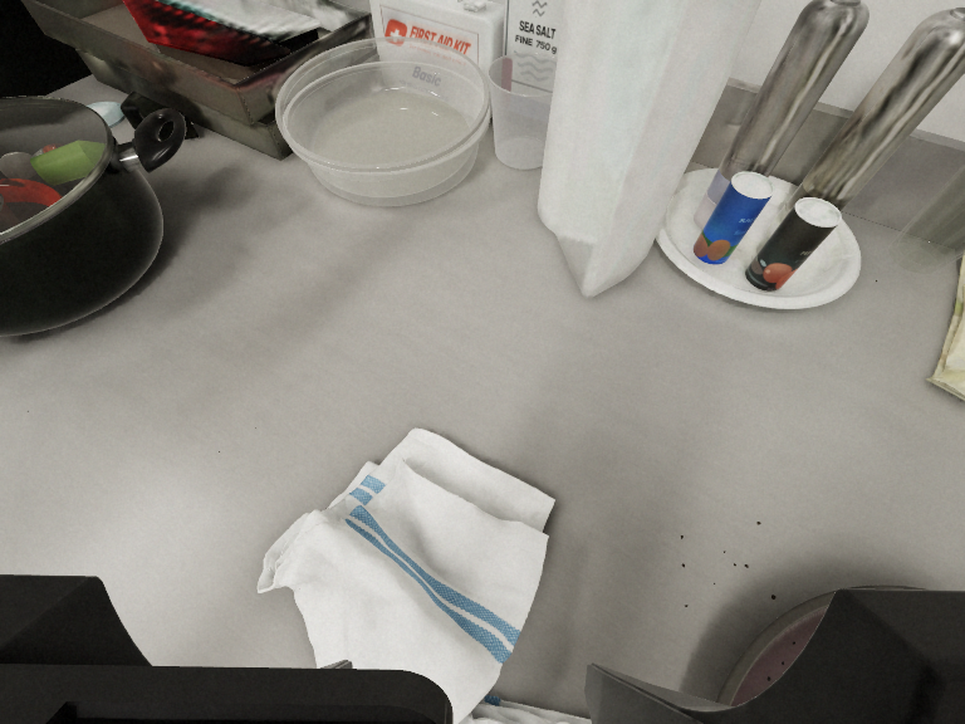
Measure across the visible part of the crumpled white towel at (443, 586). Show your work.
True size ≈ 15.2 cm
Edge pixels: (308, 512), (521, 629)
Size in the image = √((521 - 308)² + (629 - 512)²) = 243 px
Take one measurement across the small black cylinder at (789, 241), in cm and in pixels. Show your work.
True size ≈ 4.1 cm
Edge pixels: (776, 230), (807, 258)
Size in the image = √((807 - 776)² + (258 - 230)²) = 42 px
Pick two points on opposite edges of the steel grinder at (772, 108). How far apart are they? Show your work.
True size ≈ 5.0 cm
Edge pixels: (755, 97), (800, 127)
Size in the image = √((800 - 755)² + (127 - 97)²) = 54 px
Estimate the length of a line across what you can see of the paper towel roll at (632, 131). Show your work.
True size ≈ 14.3 cm
Edge pixels: (551, 97), (690, 156)
Size in the image = √((690 - 551)² + (156 - 97)²) = 151 px
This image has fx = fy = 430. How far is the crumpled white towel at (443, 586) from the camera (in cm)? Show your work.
Distance from the camera = focal length · true size / size in the image = 430 · 15.2 / 243 = 26.9 cm
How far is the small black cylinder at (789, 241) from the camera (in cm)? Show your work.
Distance from the camera = focal length · true size / size in the image = 430 · 4.1 / 42 = 42.0 cm
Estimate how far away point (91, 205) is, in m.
0.383
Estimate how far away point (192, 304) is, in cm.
45.0
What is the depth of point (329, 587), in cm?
27.6
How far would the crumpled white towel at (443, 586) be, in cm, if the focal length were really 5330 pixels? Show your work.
Distance from the camera = focal length · true size / size in the image = 5330 · 15.2 / 243 = 333.4 cm
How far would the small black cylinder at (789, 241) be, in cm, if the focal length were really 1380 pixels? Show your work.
Distance from the camera = focal length · true size / size in the image = 1380 · 4.1 / 42 = 134.7 cm
